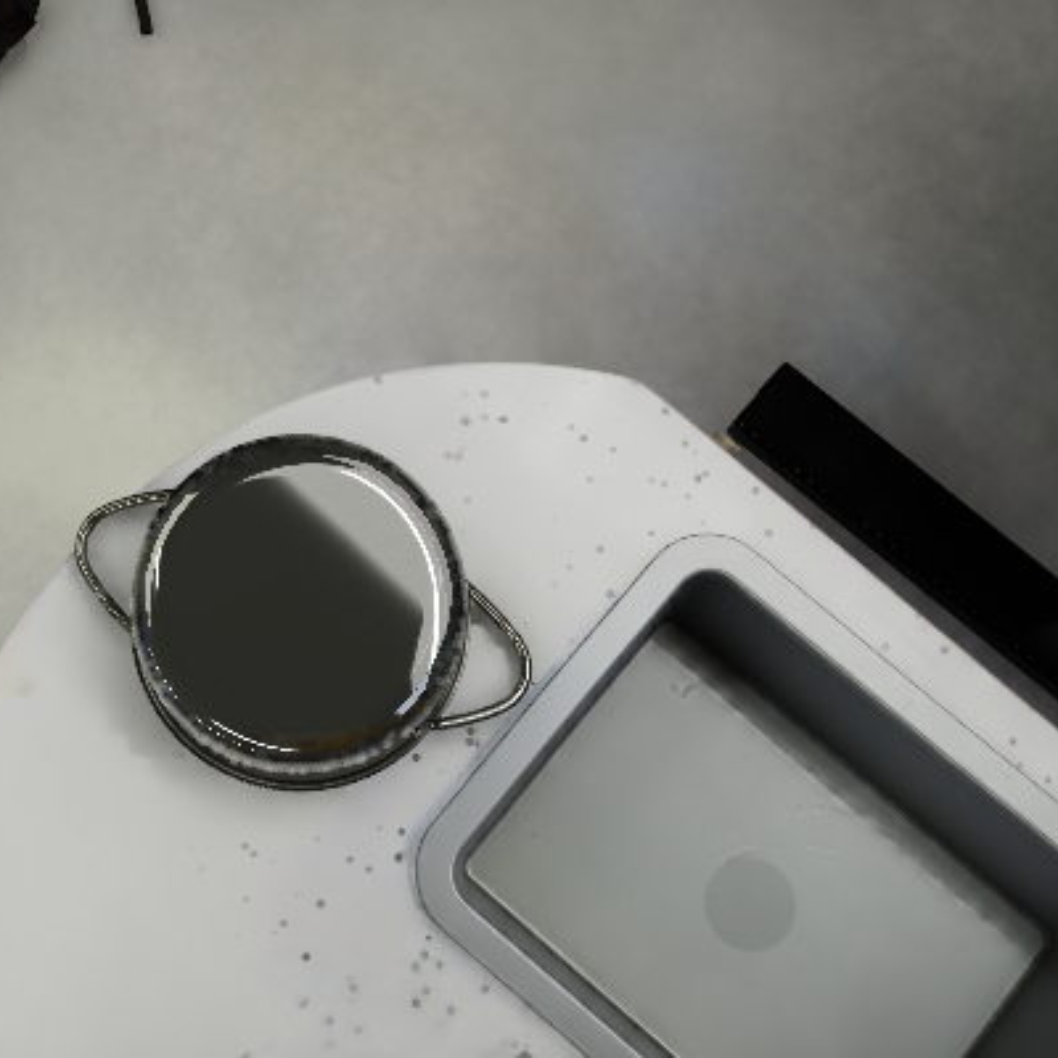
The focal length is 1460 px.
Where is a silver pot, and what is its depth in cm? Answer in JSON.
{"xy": [294, 625], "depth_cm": 49.4}
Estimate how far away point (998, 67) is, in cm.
122.4
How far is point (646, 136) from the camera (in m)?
1.207
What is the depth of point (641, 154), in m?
1.204
